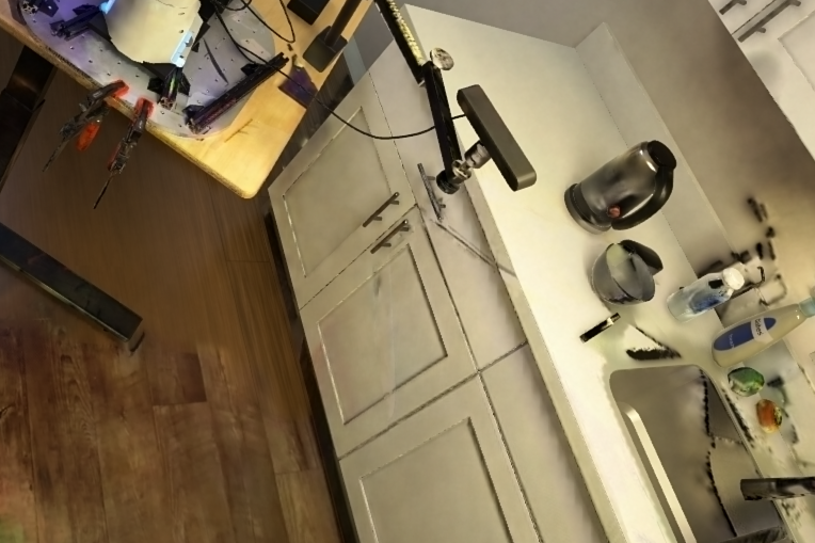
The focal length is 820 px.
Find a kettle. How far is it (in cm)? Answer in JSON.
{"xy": [624, 182], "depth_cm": 176.8}
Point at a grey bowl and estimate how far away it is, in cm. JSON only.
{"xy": [613, 274], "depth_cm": 179.0}
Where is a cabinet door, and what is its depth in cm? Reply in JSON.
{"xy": [324, 191], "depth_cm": 229.5}
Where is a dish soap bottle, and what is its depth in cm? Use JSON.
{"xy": [726, 341], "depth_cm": 182.2}
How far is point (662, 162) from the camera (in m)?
1.725
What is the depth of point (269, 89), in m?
1.725
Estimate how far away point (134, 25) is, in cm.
146.9
